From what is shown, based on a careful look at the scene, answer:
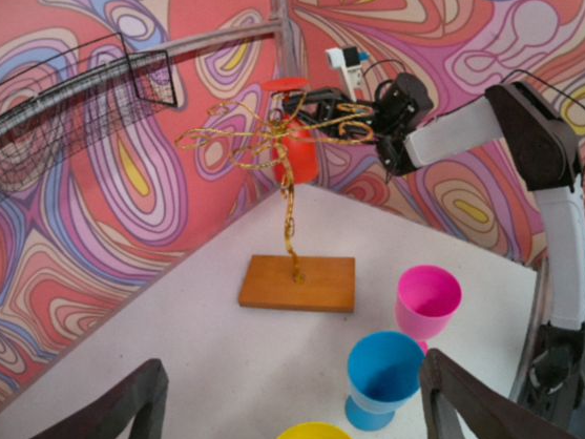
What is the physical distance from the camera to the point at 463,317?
1.509 ft

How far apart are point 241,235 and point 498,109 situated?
1.924 feet

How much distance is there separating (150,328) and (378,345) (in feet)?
1.420

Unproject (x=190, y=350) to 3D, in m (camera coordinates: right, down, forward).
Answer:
(-0.180, 0.231, 0.477)

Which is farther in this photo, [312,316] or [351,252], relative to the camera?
[351,252]

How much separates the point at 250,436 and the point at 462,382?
40.7cm

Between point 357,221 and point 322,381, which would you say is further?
point 357,221

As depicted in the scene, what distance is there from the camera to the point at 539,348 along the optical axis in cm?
36.3

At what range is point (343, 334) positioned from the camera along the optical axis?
0.476 metres

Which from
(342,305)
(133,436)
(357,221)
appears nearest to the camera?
(133,436)

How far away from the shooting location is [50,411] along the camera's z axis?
1.179 feet

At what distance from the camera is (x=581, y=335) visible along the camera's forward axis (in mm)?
236

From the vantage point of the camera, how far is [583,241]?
23.5 cm

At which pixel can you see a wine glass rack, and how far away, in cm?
(288, 290), 53.8 cm

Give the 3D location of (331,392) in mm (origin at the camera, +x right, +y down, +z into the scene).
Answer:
(59, 259, 399)

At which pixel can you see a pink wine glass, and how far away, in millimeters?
(417,287), 387 millimeters

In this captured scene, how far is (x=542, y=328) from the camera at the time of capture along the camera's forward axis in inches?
15.31

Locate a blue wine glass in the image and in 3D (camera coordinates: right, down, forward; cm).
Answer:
[384,388], at (11.9, 21.5, 33.1)

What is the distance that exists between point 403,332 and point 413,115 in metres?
0.310

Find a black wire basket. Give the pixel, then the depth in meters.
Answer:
(30,102), 0.222 meters

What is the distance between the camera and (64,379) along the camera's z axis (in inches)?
16.45
